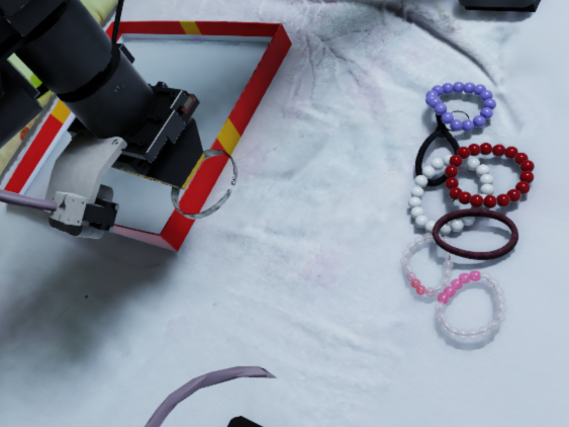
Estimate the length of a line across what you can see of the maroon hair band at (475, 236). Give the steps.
Physical size ≈ 4.0 cm
Edges: (475, 208), (475, 260)
Size in the image = 260 - 208 = 52 px
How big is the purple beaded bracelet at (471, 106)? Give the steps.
Physical size ≈ 5.1 cm
Edges: (430, 106), (495, 106)
Size in the image = 495 - 430 = 65 px
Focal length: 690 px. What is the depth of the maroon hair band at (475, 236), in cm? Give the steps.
Distance from the camera = focal length × physical size / size in the image = 690 × 4.0 / 52 = 53.1 cm
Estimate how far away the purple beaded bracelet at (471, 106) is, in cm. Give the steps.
Distance from the camera = focal length × physical size / size in the image = 690 × 5.1 / 65 = 54.1 cm
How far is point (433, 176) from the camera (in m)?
0.56
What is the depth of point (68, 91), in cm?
47.6
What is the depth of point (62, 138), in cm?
86.2
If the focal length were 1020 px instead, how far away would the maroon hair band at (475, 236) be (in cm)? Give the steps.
Distance from the camera = focal length × physical size / size in the image = 1020 × 4.0 / 52 = 78.5 cm
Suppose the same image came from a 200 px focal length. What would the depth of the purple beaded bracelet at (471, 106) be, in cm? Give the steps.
Distance from the camera = focal length × physical size / size in the image = 200 × 5.1 / 65 = 15.7 cm
